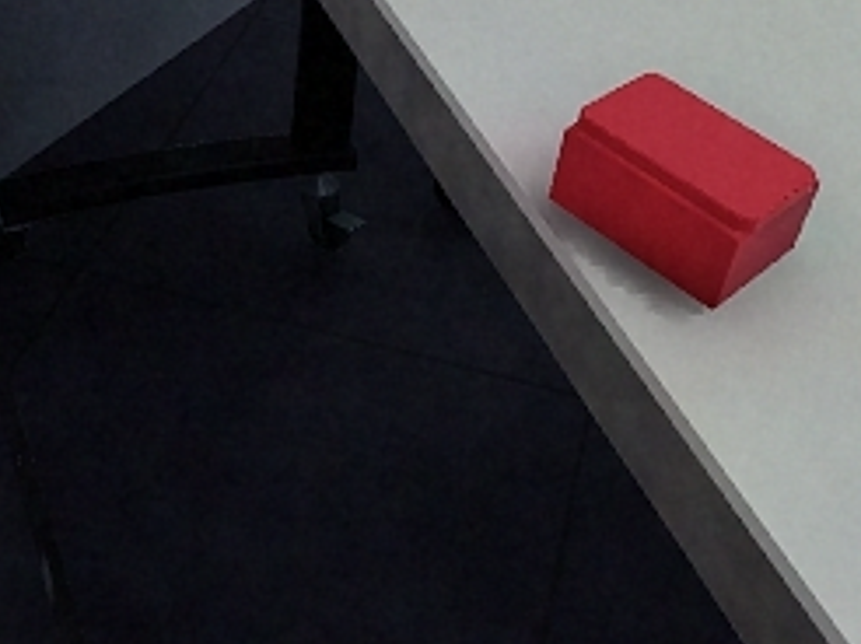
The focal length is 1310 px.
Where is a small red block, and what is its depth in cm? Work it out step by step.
Location: (726, 190)
Opposite edges: (578, 112), (785, 255)
Span in the image = √((785 - 578)² + (255 - 112)²) = 252 px
Actual span ≈ 3.6 cm
Depth = focal length × actual span / span in the image = 1310 × 3.6 / 252 = 18.7 cm
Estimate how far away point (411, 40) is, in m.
0.217
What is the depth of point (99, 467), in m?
1.080
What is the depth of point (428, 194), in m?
1.425
